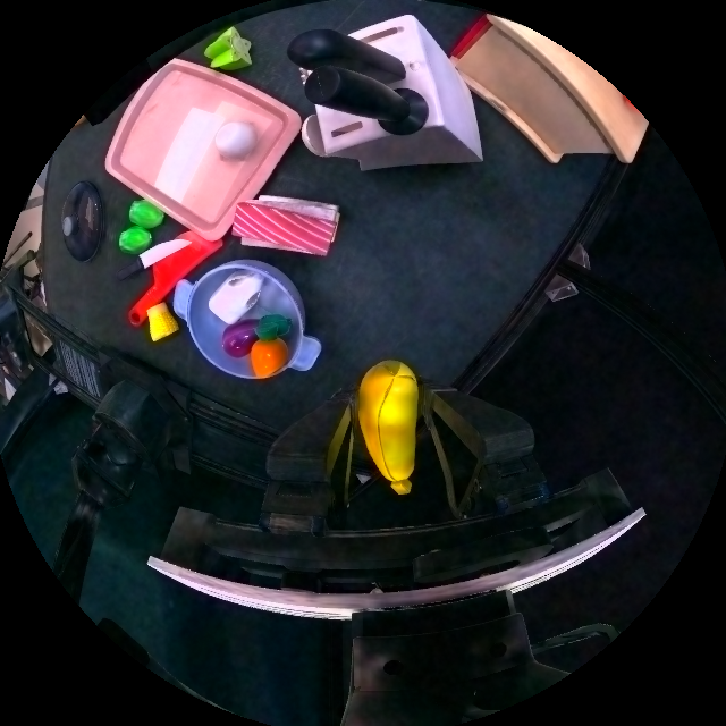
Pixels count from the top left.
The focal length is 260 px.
**Question:** Say the depth of the pink rectangular tray at 186,161. Answer in cm.
**Answer:** The depth is 16 centimetres.

**Question:** How far does the dark round lid at 93,251 lie from the point of view of this shot, in cm?
**Answer:** 18 centimetres.

**Question:** Which sits in front relative to the camera, the black handled utensil at 395,116 or the red toy utensil at 174,263?
**Answer:** The nearer one is the black handled utensil.

**Question:** Estimate how far from the lens point 407,521 is. Answer in cm.
**Answer:** The camera is 33 centimetres from point 407,521.

**Question:** Depth to point 279,332, please. Answer in cm.
**Answer:** Roughly 25 centimetres from the viewpoint.

**Question:** Measure the pink rectangular tray at 186,161 to the black handled utensil at 395,116, straight line. Answer in cm.
**Answer:** Just about 24 centimetres.

